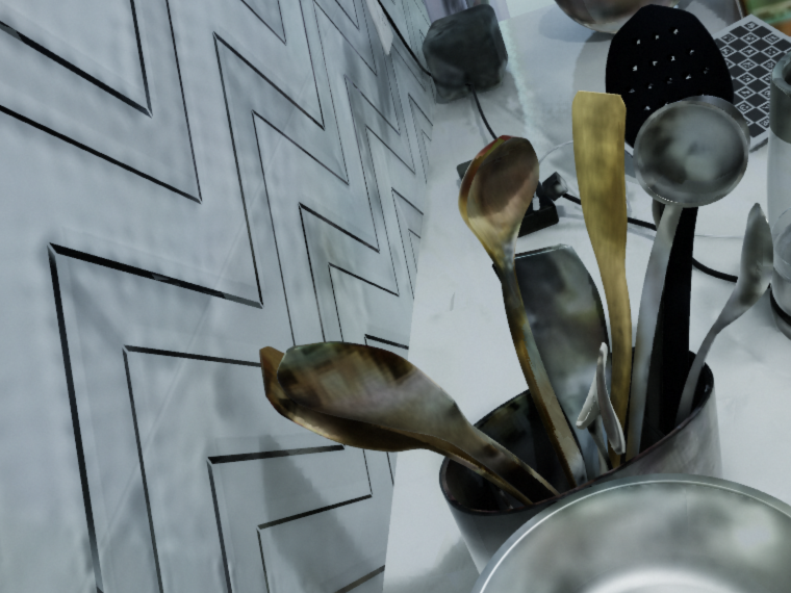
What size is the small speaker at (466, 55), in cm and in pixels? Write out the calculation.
Actual span ≈ 14.2 cm
Opposite edges: (452, 14), (479, 93)
Span in pixels = √((479 − 452)² + (93 − 14)²) = 83 px
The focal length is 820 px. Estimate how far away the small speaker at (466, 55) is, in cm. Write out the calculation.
Distance = focal length × actual span ÷ span in pixels = 820 × 14.2 ÷ 83 = 140.3 cm
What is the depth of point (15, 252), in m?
0.355
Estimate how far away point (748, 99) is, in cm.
104.4
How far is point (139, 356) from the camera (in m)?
0.426
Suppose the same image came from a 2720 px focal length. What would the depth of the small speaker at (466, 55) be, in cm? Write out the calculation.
Distance = focal length × actual span ÷ span in pixels = 2720 × 14.2 ÷ 83 = 465.3 cm
